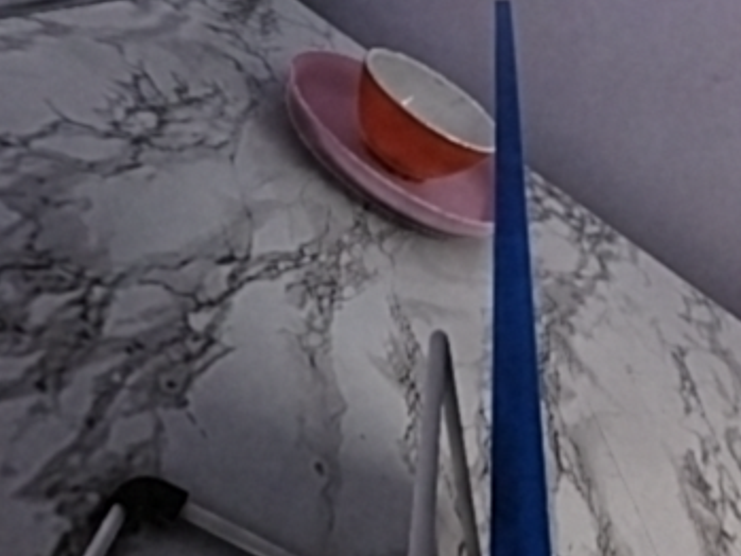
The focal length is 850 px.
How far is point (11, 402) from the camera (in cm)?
28.7
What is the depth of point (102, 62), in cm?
50.7
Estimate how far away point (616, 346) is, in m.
0.616
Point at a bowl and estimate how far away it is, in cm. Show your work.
Pixel: (408, 130)
Endpoints: (356, 94), (485, 158)
Size in pixels = sqrt((485 - 356)^2 + (158 - 94)^2) = 144 px
Physical size ≈ 10.1 cm
Distance from the camera = focal length * physical size / size in pixels = 850 * 10.1 / 144 = 59.6 cm
